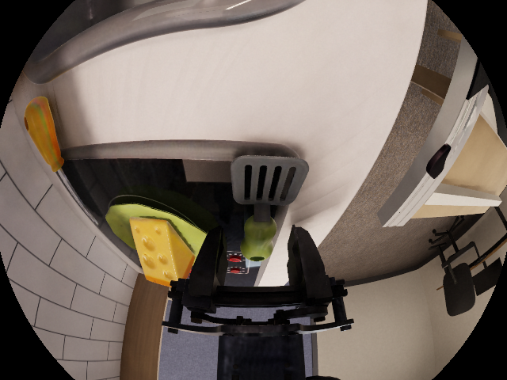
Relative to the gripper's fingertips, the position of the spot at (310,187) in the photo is higher.
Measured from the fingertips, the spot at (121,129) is 4.1 inches away.
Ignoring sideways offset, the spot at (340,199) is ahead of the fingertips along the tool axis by 0.4 inches.
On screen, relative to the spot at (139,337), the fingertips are higher.
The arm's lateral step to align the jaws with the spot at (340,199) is 2.1 inches right.
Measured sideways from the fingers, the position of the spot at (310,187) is 1.2 inches right.
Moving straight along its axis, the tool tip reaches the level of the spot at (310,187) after 0.4 inches.
